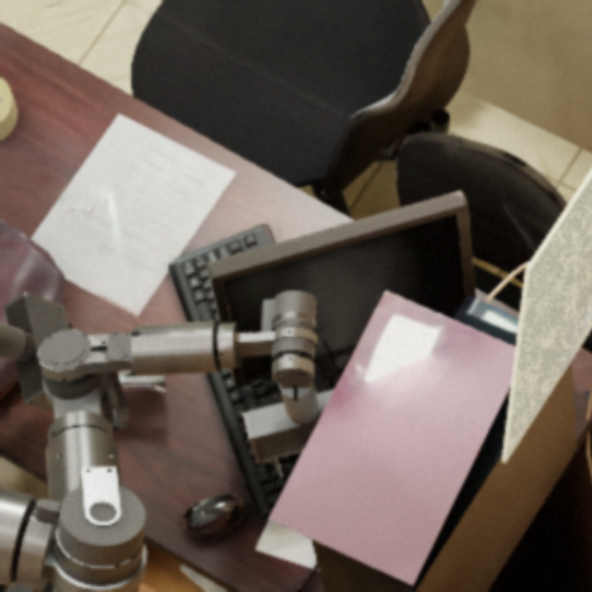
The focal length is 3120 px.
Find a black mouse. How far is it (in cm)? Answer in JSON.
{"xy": [224, 507], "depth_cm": 454.8}
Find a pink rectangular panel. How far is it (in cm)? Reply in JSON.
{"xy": [367, 443], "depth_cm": 420.1}
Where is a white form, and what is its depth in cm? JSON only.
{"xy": [128, 193], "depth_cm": 481.8}
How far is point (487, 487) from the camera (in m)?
4.220
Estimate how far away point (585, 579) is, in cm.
509.9
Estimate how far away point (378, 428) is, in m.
4.210
